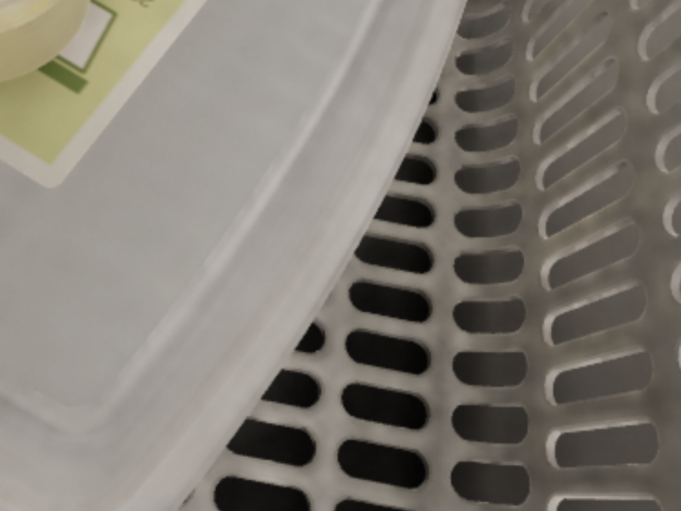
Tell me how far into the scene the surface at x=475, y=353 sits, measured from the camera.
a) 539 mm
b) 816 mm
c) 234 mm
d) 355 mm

c) 234 mm

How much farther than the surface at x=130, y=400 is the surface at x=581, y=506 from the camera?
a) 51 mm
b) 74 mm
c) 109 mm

c) 109 mm

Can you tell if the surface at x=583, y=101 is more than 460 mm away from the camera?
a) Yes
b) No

b) No

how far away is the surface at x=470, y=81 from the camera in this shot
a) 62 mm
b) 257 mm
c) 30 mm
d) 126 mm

b) 257 mm

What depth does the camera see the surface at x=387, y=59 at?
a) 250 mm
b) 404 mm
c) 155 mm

c) 155 mm

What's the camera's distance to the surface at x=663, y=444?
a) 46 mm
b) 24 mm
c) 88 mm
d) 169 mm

d) 169 mm

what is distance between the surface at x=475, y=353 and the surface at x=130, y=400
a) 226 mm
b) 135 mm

b) 135 mm

